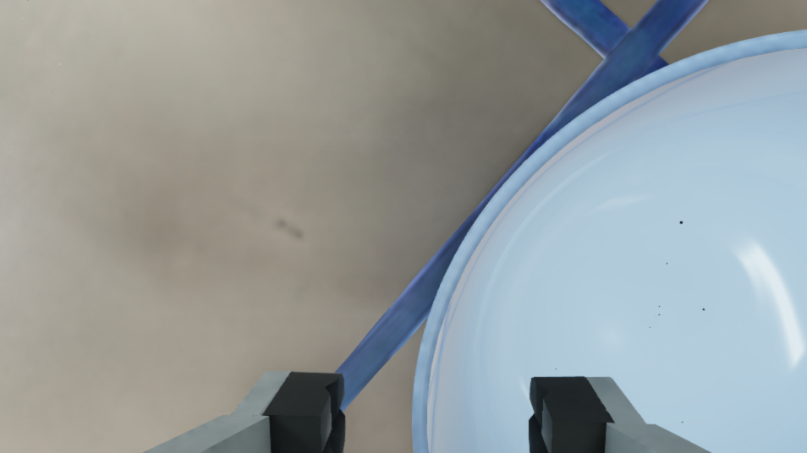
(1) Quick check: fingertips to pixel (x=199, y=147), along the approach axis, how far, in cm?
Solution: 4.9 centimetres
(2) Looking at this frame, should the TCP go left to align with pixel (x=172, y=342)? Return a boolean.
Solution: true
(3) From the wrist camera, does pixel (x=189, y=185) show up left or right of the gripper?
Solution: left
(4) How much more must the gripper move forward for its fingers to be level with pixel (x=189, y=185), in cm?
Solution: 4.9 centimetres
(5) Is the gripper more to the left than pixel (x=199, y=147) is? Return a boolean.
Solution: false
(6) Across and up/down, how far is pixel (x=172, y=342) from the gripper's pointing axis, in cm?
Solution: left 8.4 centimetres, down 1.1 centimetres
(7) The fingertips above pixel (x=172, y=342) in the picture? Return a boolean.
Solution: false
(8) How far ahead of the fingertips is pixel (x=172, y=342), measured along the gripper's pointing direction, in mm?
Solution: 49 millimetres
